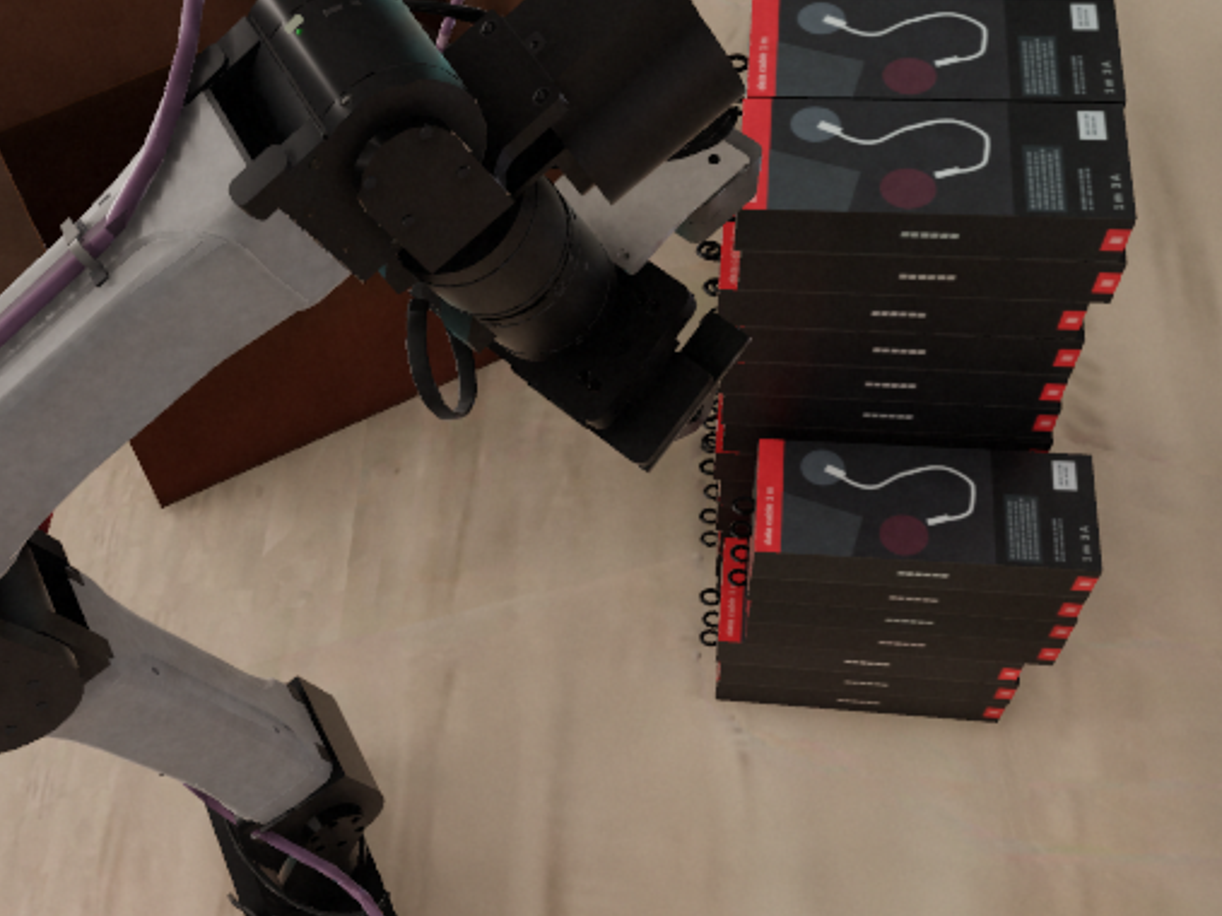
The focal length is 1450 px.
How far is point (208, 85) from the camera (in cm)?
44.9
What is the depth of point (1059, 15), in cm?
73.2
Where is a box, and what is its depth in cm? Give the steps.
Pixel: (1059, 30)
Edge pixels: (747, 43), (1120, 53)
Size in pixels = √((1120 − 747)² + (53 − 43)²) = 373 px
Real size ≈ 18.1 cm
Depth = focal length × real size ÷ size in pixels = 1450 × 18.1 ÷ 373 = 70.4 cm
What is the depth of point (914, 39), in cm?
73.3
